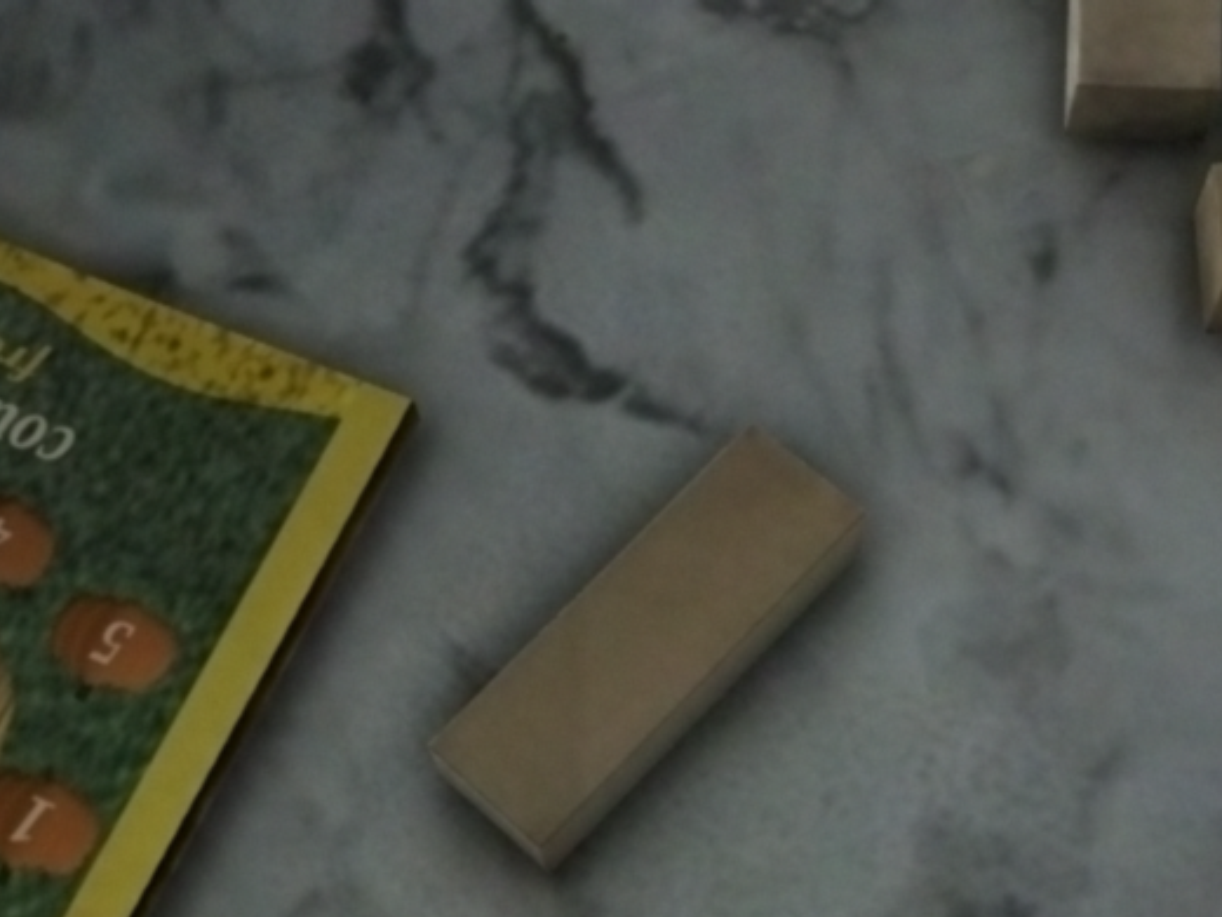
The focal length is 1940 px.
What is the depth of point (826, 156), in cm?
35.1
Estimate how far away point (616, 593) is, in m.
0.307
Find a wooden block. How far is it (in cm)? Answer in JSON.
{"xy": [569, 692], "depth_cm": 30.2}
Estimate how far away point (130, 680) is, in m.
0.316
